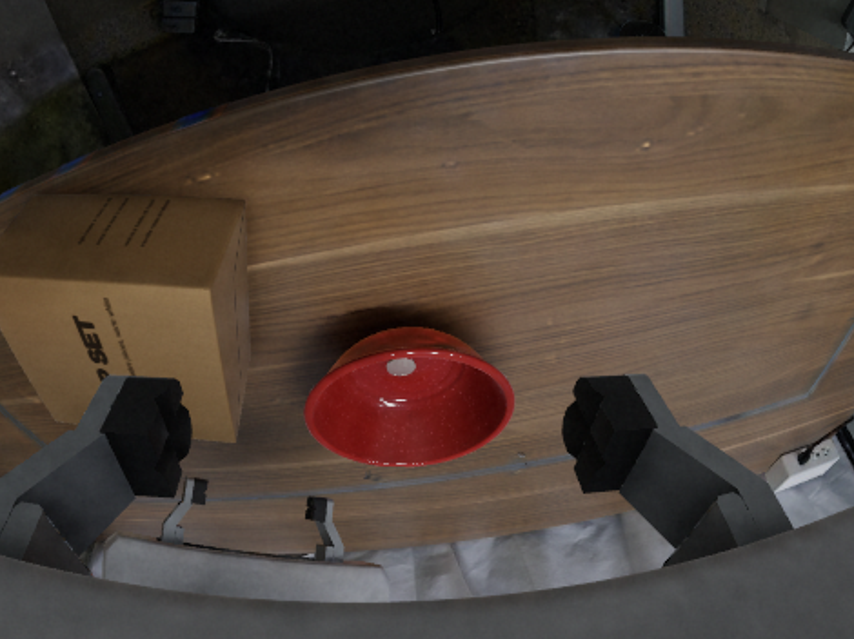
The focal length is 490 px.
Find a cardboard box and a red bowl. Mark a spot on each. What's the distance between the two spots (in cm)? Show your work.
Cardboard box: pixel (166, 253), depth ≈ 24.8 cm
Red bowl: pixel (440, 387), depth ≈ 42.9 cm
Offset across the image ≈ 20.0 cm
Depth offset = 42.9 - 24.8 = 18.1 cm
Straight-line distance = √(offset across the image² + depth offset²) = √(20.0² + 18.1²) = 27.0 cm
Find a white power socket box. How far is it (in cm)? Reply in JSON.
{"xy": [784, 472], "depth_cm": 59.0}
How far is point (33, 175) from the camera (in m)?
0.836
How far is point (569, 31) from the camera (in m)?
0.914
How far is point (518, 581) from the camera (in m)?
0.689
